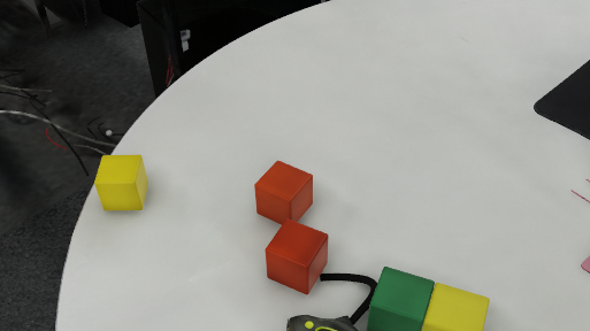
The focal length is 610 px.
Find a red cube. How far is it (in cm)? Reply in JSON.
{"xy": [305, 259], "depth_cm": 61.1}
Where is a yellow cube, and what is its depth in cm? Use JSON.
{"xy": [453, 325], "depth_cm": 54.6}
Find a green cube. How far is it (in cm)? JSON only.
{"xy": [393, 308], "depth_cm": 56.3}
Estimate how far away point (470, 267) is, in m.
0.649
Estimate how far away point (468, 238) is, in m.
0.676
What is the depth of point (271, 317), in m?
0.624
